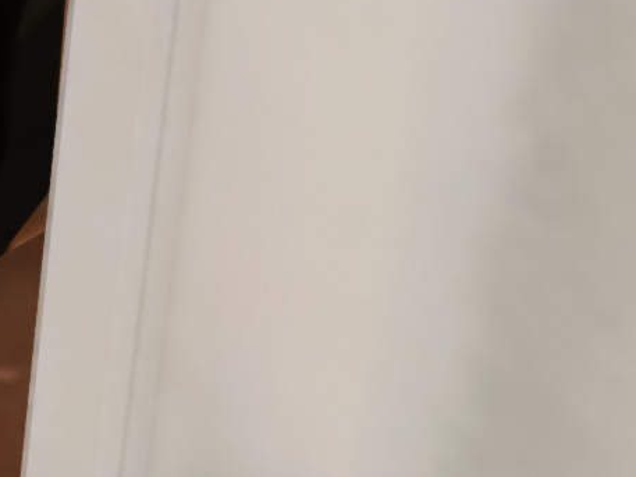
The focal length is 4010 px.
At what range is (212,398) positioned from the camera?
260mm

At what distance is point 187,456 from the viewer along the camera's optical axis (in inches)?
10.38

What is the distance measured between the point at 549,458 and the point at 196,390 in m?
0.025

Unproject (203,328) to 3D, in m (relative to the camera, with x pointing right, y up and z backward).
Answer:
(-0.007, -0.006, -0.258)

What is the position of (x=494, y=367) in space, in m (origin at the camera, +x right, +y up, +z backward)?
(0.011, -0.008, -0.248)

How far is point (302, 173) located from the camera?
248 mm

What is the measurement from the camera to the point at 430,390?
0.252 metres

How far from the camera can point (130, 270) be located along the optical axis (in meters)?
0.256

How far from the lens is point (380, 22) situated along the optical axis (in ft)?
0.789

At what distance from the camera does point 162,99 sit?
9.82 inches

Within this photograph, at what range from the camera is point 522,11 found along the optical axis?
0.773ft

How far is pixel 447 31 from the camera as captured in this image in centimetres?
23.9

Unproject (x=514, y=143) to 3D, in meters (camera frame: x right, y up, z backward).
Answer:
(0.012, 0.006, -0.240)
